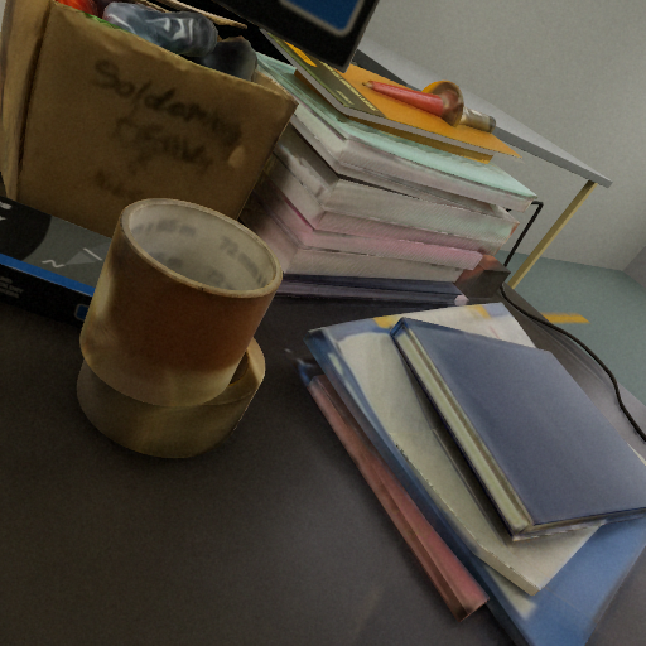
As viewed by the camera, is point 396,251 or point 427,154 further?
point 396,251

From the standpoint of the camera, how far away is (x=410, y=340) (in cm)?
42.8

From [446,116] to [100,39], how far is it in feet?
1.221

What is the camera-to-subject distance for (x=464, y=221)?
59.5 cm

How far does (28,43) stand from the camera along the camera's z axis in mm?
350

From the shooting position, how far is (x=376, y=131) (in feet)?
1.592

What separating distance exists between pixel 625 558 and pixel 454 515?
17.9cm

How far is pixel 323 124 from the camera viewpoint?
17.43 inches

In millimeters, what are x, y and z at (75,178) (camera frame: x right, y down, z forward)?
(-184, -107, 396)

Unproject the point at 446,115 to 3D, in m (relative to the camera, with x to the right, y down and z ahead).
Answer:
(0.135, -0.228, 0.588)

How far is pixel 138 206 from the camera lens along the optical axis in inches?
10.64

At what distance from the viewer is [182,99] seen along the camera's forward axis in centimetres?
38.9

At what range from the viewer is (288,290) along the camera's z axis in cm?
50.8

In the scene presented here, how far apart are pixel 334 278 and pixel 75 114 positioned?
27.0cm

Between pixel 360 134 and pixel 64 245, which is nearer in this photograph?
pixel 64 245

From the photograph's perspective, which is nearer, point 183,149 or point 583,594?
point 583,594

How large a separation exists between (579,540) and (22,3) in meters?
0.539

